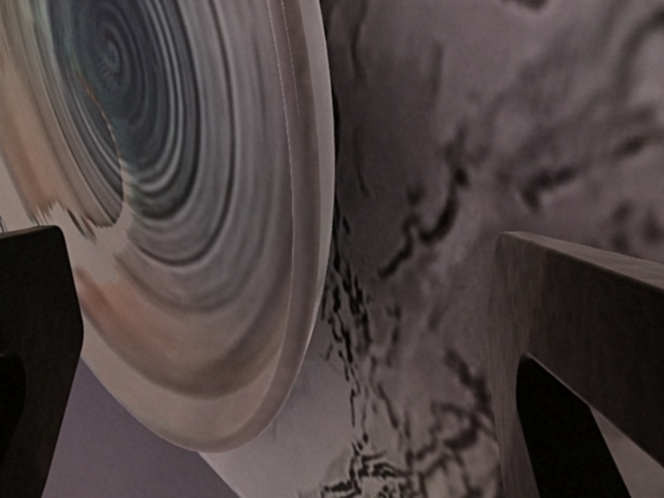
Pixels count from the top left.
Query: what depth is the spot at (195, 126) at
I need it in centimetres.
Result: 14.1 centimetres
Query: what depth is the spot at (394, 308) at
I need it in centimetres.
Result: 12.4 centimetres
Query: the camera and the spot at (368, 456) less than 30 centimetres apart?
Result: yes
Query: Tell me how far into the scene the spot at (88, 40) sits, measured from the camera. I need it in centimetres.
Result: 16.9 centimetres
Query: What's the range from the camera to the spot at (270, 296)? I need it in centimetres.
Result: 13.7 centimetres
